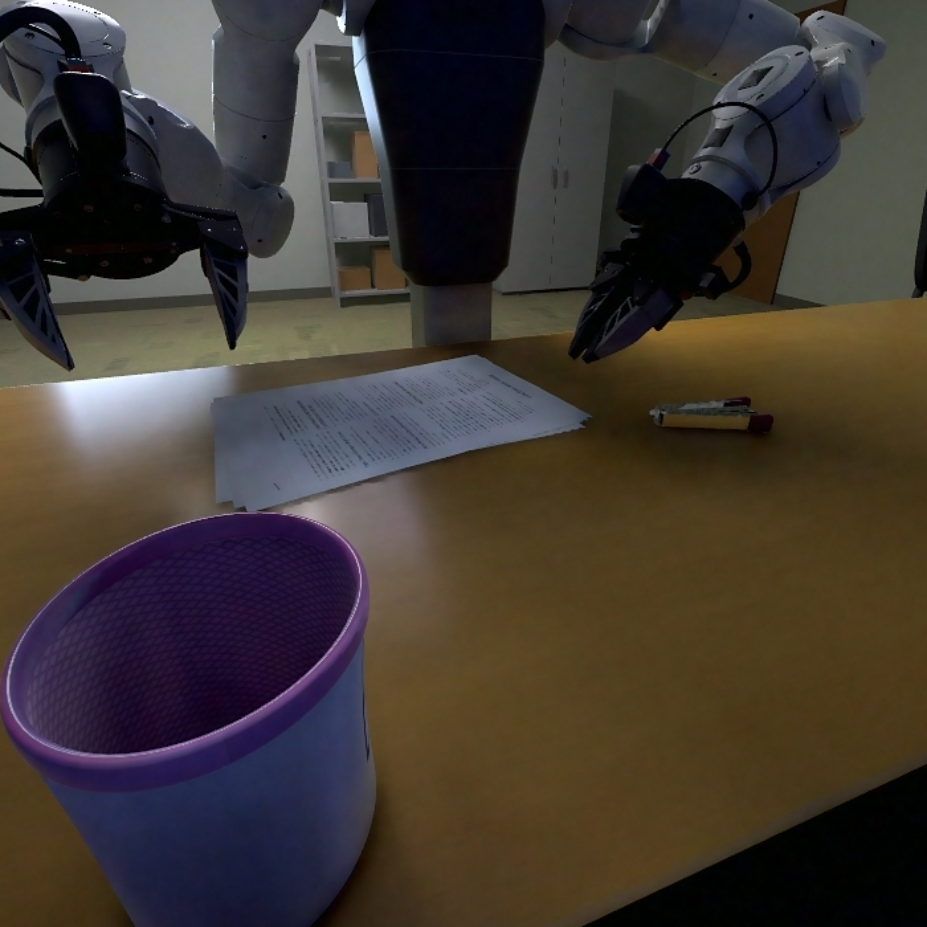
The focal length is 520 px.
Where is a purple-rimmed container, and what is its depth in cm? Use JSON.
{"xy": [172, 783], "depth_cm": 10.7}
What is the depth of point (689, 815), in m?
0.183
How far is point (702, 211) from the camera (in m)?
0.426
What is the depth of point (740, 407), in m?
0.466
